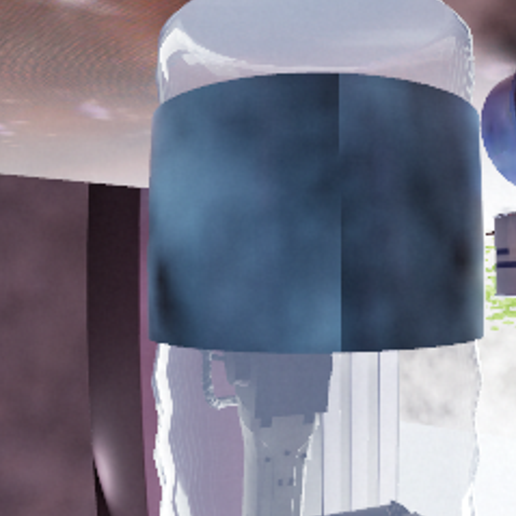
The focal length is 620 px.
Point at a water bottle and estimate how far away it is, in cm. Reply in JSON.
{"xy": [253, 242], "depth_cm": 8.7}
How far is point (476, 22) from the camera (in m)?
0.119
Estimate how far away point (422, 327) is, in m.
0.089
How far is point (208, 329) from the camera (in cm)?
8.9
